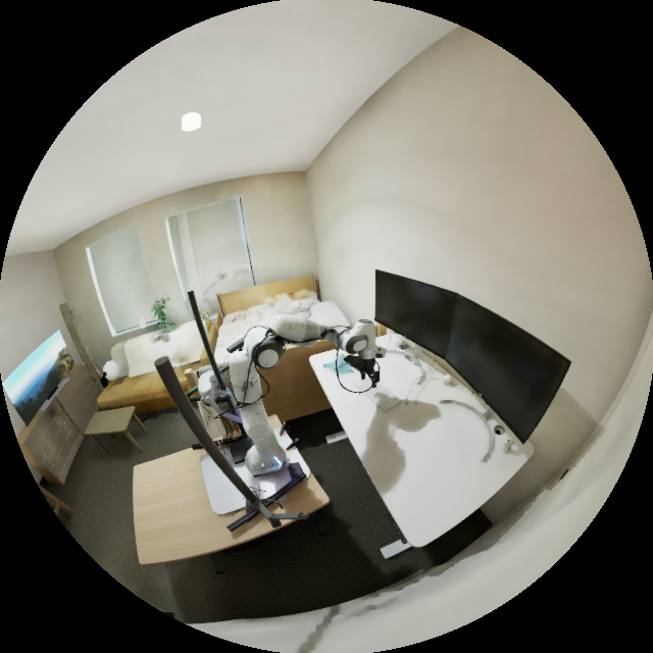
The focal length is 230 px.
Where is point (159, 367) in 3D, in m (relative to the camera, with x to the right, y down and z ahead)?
(-0.300, 0.074, 0.327)

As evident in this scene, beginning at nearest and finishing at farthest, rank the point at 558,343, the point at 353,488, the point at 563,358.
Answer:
the point at 563,358 → the point at 558,343 → the point at 353,488

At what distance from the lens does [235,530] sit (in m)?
0.670

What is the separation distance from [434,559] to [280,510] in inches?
45.82

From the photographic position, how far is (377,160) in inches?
53.25

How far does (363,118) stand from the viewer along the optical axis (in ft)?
4.132

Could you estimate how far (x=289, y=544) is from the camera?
1.060 meters

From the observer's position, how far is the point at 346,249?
2.366 m

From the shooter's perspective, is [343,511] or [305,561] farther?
[343,511]

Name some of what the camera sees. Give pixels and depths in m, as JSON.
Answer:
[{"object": "monitor", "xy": [523, 373], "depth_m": 0.558}]

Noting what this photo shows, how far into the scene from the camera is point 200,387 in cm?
102.0

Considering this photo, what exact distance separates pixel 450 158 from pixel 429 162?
164 mm

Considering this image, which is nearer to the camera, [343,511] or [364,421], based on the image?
[364,421]

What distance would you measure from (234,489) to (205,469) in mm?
226

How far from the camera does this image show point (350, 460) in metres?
1.716

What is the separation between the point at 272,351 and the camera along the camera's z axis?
28.14 inches

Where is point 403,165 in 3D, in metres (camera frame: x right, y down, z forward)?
(0.488, -1.017, 1.130)

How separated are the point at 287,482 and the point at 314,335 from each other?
74.5 centimetres
